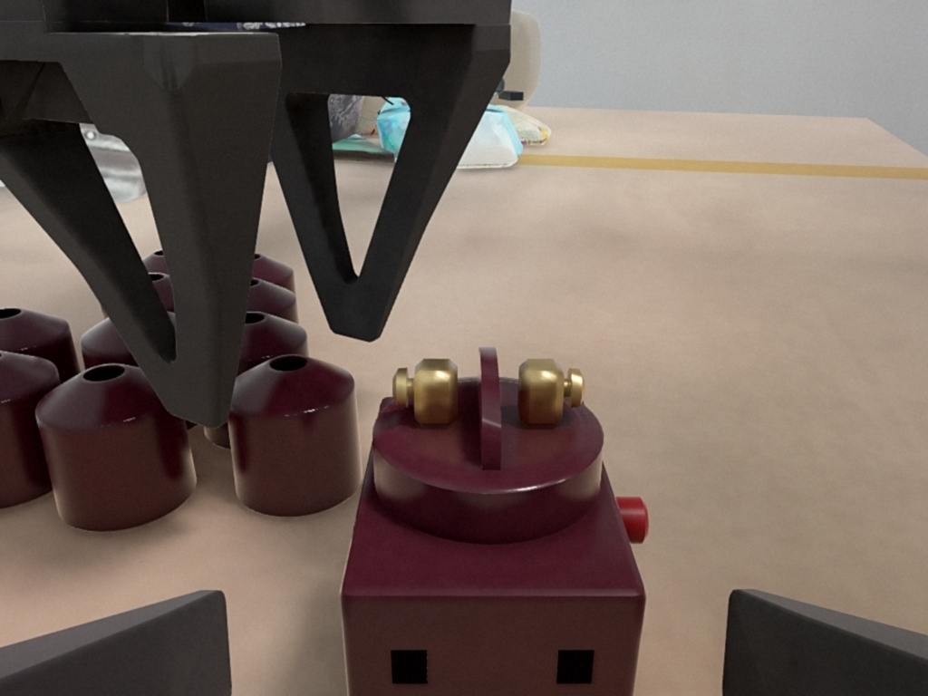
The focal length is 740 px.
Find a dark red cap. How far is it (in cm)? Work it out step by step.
Position in the image: (96, 468)
Endpoints: (98, 366), (135, 527)
Apparent span = sqrt((135 - 98)^2 + (527 - 366)^2) = 165 px
True span: about 3.7 cm
Depth = focal length * true span / apparent span = 740 * 3.7 / 165 = 16.6 cm
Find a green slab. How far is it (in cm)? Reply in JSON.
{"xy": [370, 150], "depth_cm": 61.4}
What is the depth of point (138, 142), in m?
0.103
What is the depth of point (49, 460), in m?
0.160
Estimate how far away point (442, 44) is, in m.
0.153
